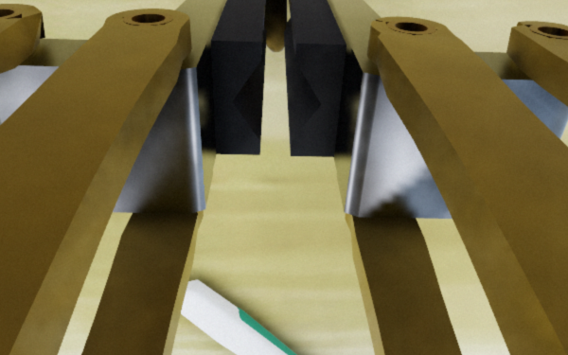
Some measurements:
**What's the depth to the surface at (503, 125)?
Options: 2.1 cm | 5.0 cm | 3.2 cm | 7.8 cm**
3.2 cm

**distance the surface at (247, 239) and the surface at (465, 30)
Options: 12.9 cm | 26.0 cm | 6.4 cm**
12.9 cm

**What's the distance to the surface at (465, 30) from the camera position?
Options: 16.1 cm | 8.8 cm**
16.1 cm

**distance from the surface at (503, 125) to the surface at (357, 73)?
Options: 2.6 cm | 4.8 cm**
2.6 cm

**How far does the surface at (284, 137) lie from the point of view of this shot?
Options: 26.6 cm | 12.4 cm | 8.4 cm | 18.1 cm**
18.1 cm

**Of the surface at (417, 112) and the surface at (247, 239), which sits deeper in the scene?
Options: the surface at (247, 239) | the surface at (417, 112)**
the surface at (247, 239)

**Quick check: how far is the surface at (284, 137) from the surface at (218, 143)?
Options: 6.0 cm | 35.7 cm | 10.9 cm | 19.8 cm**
10.9 cm

